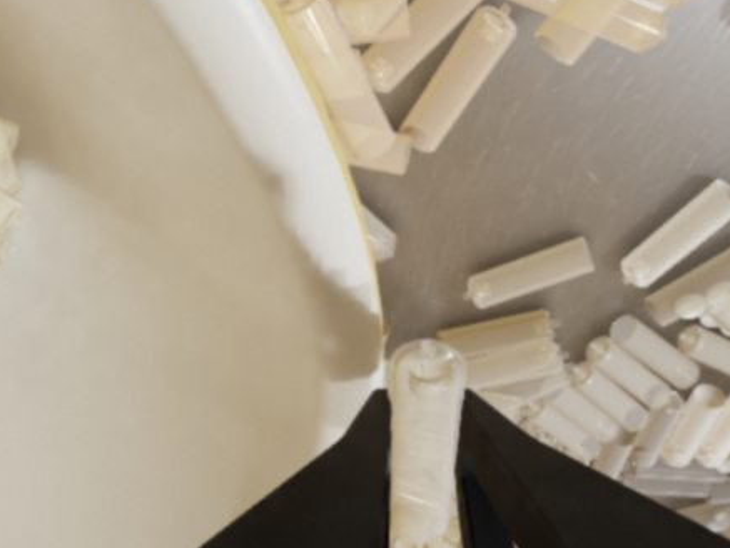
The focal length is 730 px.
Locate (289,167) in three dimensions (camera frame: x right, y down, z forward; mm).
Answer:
(-13, -19, 130)

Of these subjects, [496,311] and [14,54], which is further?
[496,311]

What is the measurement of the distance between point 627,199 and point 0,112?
23.0 cm

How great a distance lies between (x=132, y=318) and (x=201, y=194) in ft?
0.335

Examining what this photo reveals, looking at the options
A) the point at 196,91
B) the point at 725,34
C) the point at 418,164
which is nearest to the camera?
the point at 196,91

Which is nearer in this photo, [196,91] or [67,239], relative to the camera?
[196,91]

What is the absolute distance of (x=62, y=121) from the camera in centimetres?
22.8

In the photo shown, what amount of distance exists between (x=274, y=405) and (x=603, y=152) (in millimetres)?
151

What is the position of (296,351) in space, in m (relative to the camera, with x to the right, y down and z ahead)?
(-0.017, 0.020, 0.186)

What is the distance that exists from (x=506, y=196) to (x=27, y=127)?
0.573 feet

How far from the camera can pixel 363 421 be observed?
121mm

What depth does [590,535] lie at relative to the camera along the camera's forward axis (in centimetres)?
7.8

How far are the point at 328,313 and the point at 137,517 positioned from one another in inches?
7.01

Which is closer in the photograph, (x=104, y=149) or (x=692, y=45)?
(x=104, y=149)

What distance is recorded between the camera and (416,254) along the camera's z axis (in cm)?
30.3

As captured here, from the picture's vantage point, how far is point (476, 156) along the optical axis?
269 mm

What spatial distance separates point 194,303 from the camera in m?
0.222

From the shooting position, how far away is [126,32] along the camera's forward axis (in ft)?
0.463

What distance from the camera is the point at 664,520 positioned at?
0.268ft

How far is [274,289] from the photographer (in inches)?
6.92

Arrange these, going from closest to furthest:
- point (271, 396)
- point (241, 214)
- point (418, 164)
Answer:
1. point (241, 214)
2. point (271, 396)
3. point (418, 164)

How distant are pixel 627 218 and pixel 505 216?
0.157 ft

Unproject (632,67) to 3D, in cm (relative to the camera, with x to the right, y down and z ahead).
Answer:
(8.9, -6.9, 24.3)
